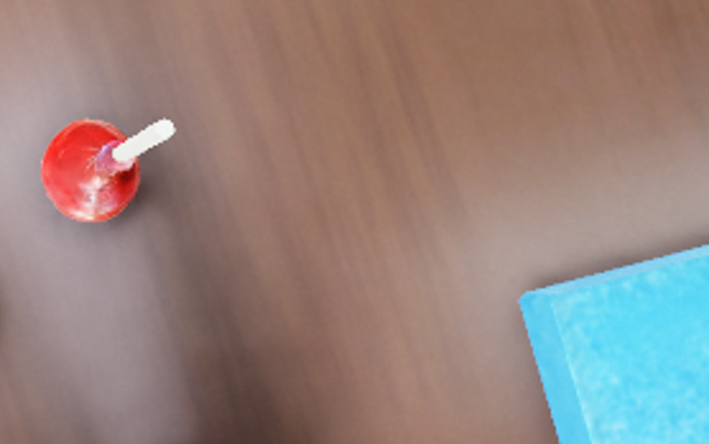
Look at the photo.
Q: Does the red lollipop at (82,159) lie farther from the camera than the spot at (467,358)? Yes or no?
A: No
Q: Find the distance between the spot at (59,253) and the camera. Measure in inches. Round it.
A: About 8 inches
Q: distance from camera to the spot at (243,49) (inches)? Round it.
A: About 9 inches
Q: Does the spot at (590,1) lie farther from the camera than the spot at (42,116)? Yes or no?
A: Yes
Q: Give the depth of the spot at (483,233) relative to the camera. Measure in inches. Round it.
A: About 10 inches
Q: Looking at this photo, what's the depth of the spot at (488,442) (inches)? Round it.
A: About 9 inches
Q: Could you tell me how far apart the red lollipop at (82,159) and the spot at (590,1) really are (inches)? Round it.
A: About 6 inches
